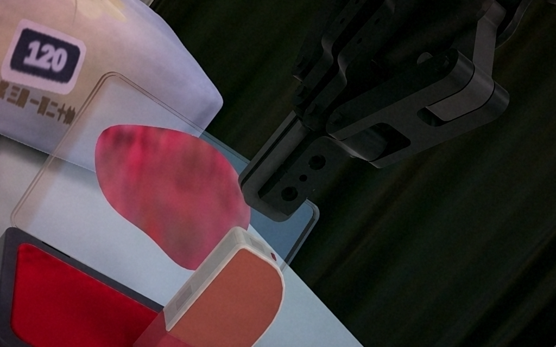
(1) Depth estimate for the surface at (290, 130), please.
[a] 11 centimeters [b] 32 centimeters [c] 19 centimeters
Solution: b
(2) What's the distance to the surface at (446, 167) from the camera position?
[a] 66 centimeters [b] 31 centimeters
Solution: a
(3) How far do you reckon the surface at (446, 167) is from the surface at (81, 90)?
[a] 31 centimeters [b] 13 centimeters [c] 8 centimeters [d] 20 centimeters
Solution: a
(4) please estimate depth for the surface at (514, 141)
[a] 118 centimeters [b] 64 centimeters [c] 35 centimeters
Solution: b
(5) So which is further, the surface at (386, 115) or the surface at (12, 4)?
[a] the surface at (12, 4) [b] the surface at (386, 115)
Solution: a
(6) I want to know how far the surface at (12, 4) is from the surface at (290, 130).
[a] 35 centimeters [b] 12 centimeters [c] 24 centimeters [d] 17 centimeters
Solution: d
